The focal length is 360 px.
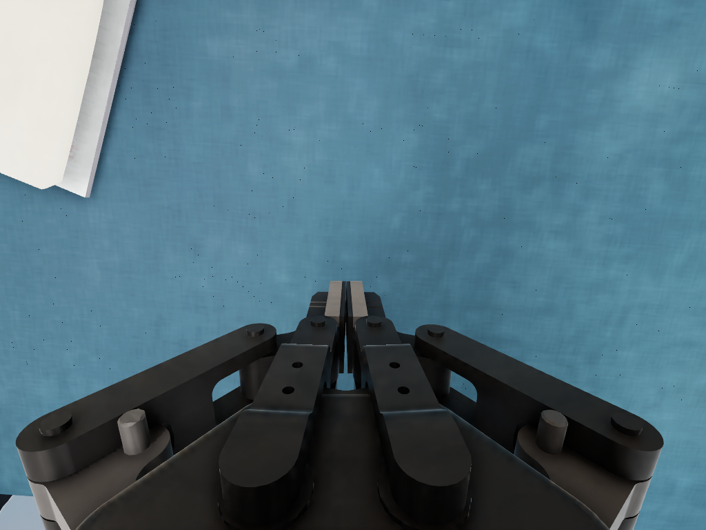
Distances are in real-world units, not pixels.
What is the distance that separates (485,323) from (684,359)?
14.4cm

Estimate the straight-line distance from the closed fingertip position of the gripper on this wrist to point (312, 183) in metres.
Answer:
0.11

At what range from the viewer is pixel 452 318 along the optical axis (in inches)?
9.73

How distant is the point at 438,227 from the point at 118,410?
19.7 cm

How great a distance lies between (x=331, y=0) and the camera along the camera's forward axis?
0.664 feet

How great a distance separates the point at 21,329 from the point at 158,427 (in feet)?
0.85

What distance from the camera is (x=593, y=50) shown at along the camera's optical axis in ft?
0.68

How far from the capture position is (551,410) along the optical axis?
0.249 ft

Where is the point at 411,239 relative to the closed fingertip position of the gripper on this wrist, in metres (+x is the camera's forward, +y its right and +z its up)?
(0.083, 0.041, 0.035)

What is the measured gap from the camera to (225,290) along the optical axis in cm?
24.5

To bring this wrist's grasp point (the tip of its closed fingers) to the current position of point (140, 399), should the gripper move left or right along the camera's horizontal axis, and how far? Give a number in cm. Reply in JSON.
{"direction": "left", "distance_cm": 4.3}

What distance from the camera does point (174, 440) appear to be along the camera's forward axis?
0.08 meters

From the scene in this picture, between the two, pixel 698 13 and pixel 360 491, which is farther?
pixel 698 13

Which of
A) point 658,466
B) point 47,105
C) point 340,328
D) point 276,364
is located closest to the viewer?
point 276,364

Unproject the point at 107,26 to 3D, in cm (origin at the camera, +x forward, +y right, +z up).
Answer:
(20.4, -13.9, 13.6)

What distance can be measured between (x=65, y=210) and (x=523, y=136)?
0.967 ft

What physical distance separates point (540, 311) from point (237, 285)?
0.21m

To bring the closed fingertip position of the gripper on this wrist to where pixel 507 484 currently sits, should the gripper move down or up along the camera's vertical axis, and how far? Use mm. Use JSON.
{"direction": "down", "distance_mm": 18}

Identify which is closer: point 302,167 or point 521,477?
point 521,477

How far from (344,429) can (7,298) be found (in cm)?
29.7

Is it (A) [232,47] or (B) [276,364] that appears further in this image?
(A) [232,47]

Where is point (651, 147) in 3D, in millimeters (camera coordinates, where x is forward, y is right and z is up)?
(218, 182, 72)

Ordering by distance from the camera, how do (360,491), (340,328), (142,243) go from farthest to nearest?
(142,243) > (340,328) > (360,491)

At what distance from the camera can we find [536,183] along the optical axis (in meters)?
0.22

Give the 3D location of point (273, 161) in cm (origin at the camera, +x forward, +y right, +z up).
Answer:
(22.4, -5.0, 6.5)

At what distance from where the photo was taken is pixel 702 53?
206mm

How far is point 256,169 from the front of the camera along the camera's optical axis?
225mm
